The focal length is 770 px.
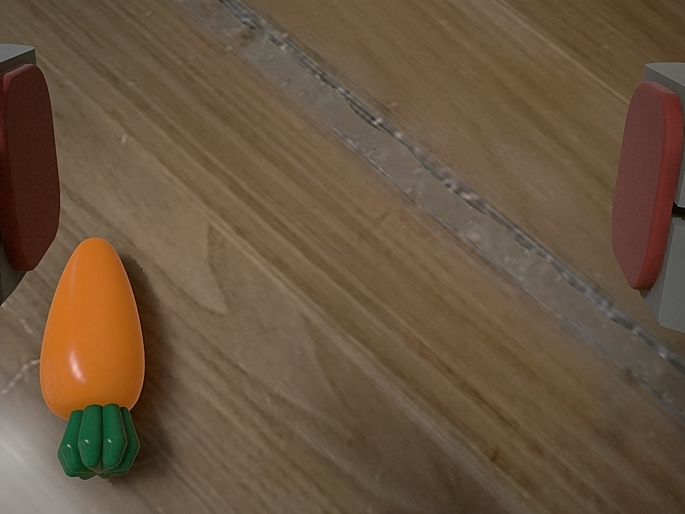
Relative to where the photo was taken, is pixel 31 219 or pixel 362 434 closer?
pixel 31 219

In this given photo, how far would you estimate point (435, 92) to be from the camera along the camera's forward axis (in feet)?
1.157

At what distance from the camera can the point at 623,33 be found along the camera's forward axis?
0.367 meters

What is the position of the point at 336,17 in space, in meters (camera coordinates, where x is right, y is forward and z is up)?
(-0.003, 0.367, 0.114)

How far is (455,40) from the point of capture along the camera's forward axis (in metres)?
0.363

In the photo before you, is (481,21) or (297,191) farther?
(481,21)

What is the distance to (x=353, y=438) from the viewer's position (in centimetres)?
29.4

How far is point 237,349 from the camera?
306 millimetres

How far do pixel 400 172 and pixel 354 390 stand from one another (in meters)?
0.098

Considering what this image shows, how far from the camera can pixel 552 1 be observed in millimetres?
373

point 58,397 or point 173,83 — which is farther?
point 173,83

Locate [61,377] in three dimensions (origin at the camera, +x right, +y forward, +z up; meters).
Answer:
(-0.097, 0.265, -0.041)

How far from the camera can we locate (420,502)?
286 millimetres

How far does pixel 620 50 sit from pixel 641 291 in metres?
0.272

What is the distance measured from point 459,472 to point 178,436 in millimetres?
107

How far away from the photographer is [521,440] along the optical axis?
0.295 m

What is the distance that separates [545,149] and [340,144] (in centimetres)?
9.1
